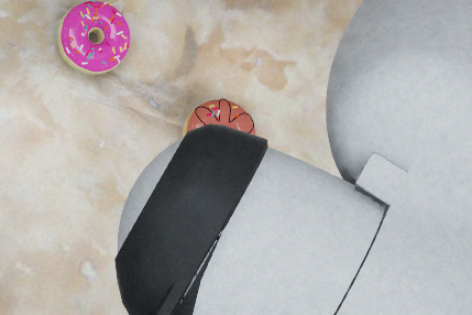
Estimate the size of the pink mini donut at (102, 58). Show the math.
Actual span ≈ 5.5 cm
Edge pixels: (67, 11), (119, 63)
Apparent span = √((119 − 67)² + (63 − 11)²) = 74 px
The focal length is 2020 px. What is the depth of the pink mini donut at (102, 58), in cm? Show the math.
Depth = focal length × actual span ÷ apparent span = 2020 × 5.5 ÷ 74 = 150.1 cm
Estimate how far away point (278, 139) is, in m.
1.542
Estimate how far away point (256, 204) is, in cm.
95.3
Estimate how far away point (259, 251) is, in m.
0.944
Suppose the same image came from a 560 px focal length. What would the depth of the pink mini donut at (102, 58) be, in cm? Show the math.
Depth = focal length × actual span ÷ apparent span = 560 × 5.5 ÷ 74 = 41.6 cm
